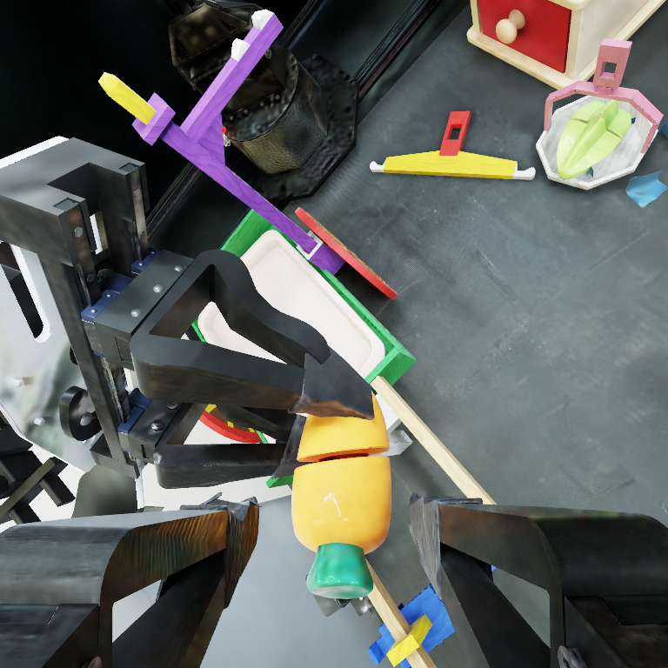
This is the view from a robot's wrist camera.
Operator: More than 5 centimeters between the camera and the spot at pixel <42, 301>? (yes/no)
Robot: Yes
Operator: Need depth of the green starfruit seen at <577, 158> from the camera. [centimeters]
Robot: 36.5 centimeters
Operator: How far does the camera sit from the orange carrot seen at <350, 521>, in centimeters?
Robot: 11.8 centimeters
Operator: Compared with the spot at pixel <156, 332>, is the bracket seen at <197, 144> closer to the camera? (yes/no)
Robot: No
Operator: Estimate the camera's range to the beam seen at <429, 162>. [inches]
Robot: 18.3 inches
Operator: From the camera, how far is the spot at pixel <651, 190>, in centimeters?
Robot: 37.0 centimeters
